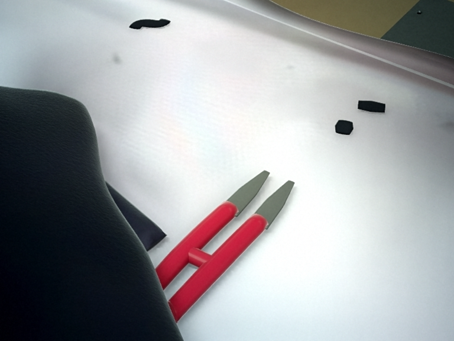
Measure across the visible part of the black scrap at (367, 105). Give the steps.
Actual span ≈ 1.7 cm
Edge pixels: (357, 104), (385, 108)
Apparent span = √((385 - 357)² + (108 - 104)²) = 28 px
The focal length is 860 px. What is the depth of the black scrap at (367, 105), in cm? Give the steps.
Depth = focal length · actual span / apparent span = 860 · 1.7 / 28 = 52.2 cm
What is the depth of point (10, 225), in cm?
35.1
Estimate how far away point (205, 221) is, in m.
0.432
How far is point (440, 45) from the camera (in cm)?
120.9
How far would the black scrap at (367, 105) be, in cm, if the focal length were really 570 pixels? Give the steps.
Depth = focal length · actual span / apparent span = 570 · 1.7 / 28 = 34.6 cm
